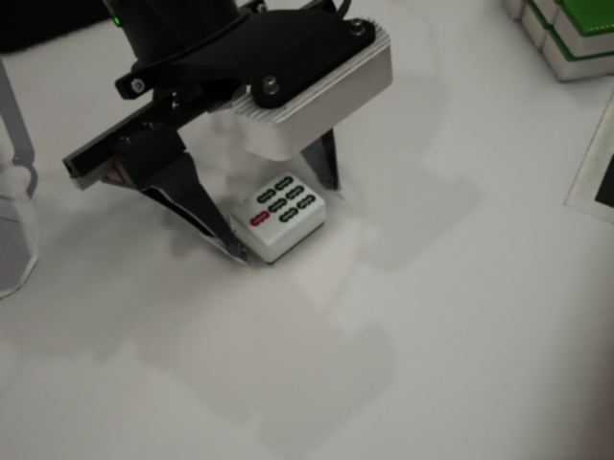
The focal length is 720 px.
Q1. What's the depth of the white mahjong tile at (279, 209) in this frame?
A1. Approx. 39.5 cm.

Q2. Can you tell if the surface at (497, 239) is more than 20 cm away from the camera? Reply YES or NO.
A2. YES.

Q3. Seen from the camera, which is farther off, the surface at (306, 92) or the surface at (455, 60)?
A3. The surface at (455, 60).

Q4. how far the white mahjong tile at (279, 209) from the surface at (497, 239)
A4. Approx. 12.5 cm.

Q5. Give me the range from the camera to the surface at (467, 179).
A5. Approx. 43.7 cm.

